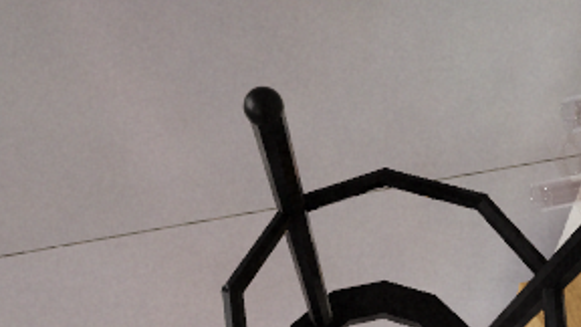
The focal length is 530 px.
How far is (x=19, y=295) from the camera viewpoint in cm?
65.5

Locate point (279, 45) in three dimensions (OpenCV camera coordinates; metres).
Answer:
(-0.007, -0.098, 0.462)

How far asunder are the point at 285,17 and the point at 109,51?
0.463 ft

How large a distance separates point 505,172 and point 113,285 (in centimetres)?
48.9

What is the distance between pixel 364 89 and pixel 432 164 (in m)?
0.14

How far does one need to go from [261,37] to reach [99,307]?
425 mm

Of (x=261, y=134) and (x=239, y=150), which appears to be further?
(x=239, y=150)

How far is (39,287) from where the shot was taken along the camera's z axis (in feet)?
2.13

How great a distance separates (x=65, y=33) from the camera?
0.44 m

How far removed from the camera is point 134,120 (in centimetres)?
50.1

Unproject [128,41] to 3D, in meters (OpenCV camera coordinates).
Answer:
(-0.124, -0.094, 0.449)

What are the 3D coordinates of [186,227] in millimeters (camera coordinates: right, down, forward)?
(-113, 72, 607)

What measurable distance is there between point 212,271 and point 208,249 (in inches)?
1.72

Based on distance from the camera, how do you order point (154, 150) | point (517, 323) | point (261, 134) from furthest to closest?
1. point (154, 150)
2. point (517, 323)
3. point (261, 134)

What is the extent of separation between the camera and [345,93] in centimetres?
50.2

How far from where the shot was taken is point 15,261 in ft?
2.02

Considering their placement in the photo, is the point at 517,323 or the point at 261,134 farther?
the point at 517,323

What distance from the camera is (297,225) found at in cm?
17.5

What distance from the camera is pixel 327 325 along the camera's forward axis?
0.749ft

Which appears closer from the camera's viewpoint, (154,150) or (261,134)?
(261,134)

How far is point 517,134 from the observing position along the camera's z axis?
56.0cm

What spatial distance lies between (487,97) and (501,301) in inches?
16.92

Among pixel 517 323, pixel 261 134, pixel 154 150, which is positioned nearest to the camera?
pixel 261 134
